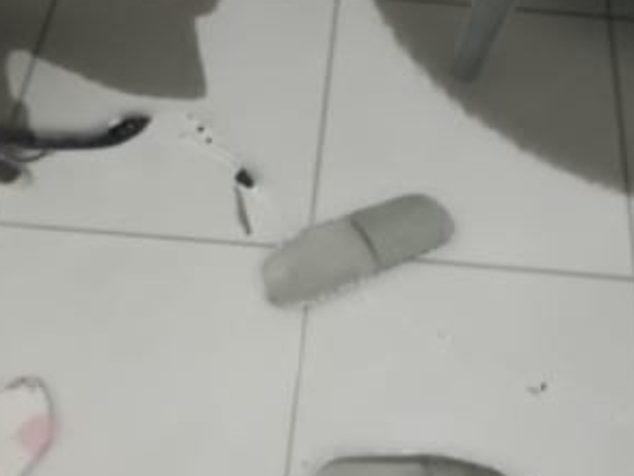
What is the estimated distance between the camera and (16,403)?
0.680m

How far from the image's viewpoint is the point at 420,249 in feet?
2.279

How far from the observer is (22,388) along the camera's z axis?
27.30 inches

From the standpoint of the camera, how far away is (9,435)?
66.6 centimetres

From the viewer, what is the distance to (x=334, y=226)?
725mm
